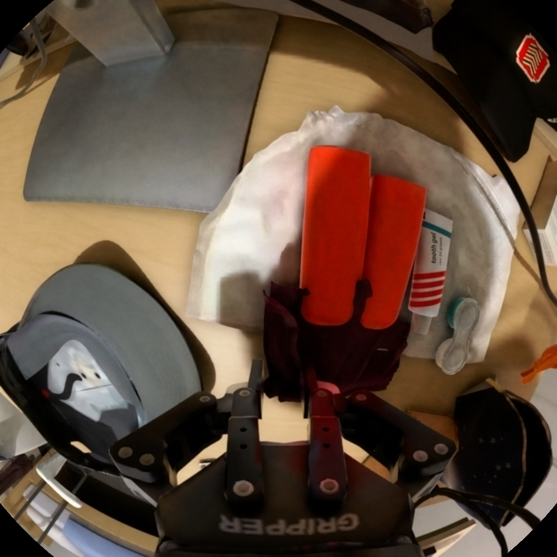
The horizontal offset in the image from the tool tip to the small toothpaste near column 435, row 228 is 11.4 cm to the right.
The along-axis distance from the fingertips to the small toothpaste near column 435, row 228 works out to 1.5 cm.
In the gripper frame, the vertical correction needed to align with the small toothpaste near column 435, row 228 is 9.8 cm up.
